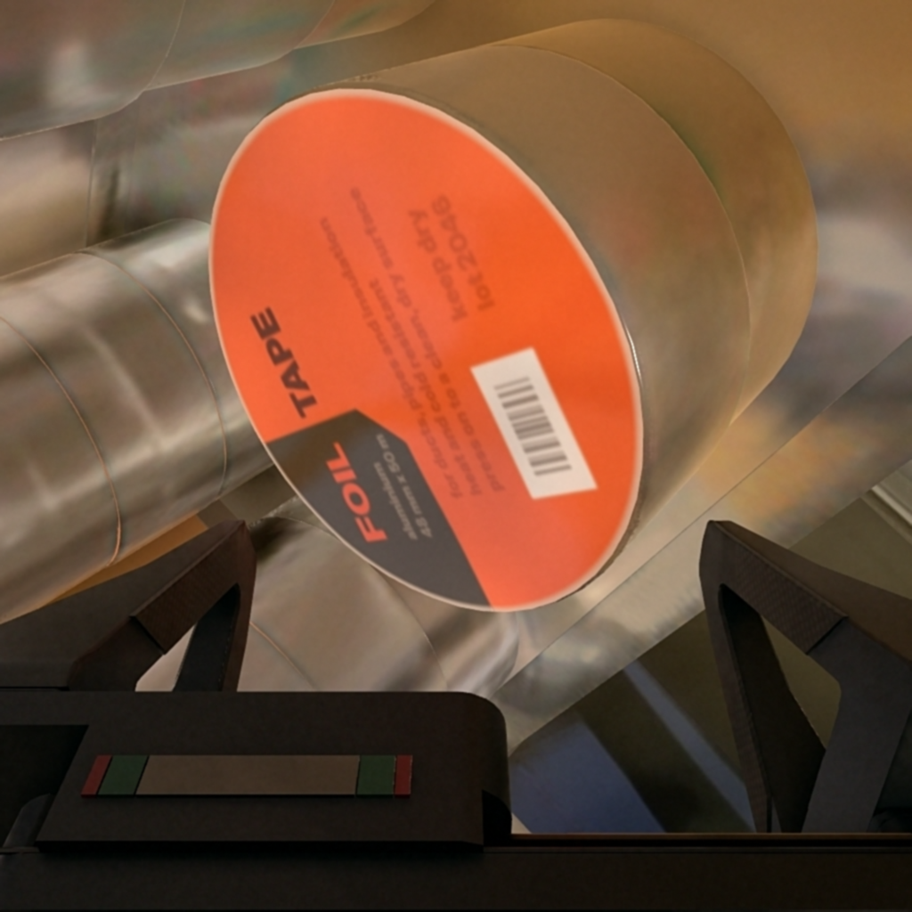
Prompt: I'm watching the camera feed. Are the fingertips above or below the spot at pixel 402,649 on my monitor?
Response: Above

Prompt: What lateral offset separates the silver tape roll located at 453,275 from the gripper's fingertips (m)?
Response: Left 0.005 m

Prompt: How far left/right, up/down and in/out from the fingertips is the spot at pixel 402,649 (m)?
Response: Left 0.024 m / down 0.121 m / forward 0.100 m

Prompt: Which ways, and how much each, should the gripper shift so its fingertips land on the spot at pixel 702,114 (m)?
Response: Right 0.052 m / up 0.074 m / forward 0.067 m

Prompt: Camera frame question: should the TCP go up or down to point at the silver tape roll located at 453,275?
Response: Up

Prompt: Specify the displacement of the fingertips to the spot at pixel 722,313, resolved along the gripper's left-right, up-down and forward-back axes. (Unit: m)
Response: Right 0.052 m / up 0.040 m / forward 0.028 m

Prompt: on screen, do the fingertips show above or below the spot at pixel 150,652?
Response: Above

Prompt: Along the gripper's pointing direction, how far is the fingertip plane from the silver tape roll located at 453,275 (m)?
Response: 0.024 m

